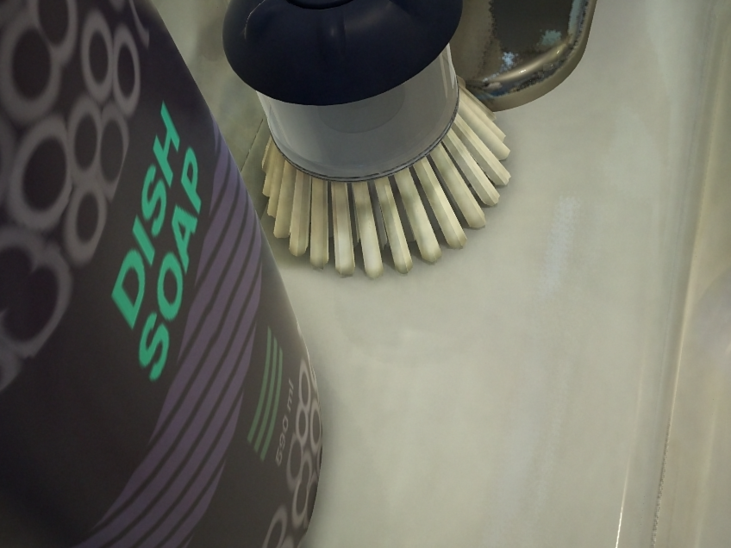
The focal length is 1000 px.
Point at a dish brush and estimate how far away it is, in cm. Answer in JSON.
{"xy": [405, 128], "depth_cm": 24.8}
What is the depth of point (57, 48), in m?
0.12
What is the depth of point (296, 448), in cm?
23.2
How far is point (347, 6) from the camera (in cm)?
22.6
